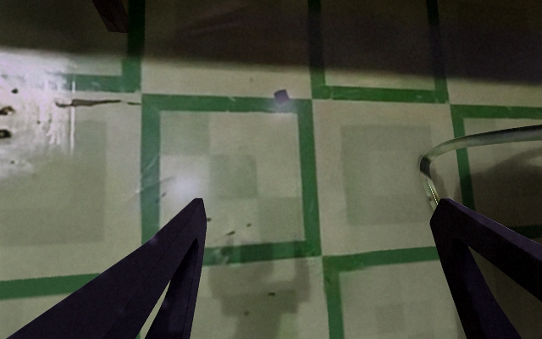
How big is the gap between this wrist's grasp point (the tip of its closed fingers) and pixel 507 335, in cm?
6.9

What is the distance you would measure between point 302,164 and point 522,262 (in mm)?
457

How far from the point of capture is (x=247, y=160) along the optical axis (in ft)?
1.68

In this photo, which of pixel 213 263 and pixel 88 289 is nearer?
pixel 88 289

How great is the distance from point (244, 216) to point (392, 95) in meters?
0.38

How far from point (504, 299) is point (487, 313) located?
65.4 centimetres

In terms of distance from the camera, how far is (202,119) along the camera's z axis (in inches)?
19.97

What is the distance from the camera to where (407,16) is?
626 mm

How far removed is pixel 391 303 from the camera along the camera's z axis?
0.53 m

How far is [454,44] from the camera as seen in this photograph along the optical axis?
2.103 feet

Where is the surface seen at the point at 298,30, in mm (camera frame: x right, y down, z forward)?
(53, -266, 568)

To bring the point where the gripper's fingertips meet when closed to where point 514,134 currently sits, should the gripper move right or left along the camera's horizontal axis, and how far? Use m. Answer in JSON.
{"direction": "right", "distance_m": 0.273}

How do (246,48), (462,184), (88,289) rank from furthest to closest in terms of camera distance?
(462,184)
(246,48)
(88,289)

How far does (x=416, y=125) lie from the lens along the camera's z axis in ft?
1.95

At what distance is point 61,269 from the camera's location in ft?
1.42

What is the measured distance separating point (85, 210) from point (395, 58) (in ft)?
2.07

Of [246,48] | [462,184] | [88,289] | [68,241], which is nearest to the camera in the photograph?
[88,289]

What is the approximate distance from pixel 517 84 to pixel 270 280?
0.69 metres

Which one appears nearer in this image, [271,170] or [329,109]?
[271,170]

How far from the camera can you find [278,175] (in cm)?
52.0

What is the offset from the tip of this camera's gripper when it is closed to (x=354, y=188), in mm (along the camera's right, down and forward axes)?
(135, 20, 431)

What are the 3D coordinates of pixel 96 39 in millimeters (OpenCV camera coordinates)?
(-288, -215, 490)

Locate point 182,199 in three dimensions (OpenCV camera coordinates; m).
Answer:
(-0.144, 0.049, 0.482)

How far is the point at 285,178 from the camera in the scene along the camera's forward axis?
20.57 inches

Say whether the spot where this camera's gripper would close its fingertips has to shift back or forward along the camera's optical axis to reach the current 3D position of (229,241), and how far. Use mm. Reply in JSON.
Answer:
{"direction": "forward", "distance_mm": 372}

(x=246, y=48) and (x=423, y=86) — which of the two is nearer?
(x=246, y=48)

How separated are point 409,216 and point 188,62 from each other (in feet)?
1.62
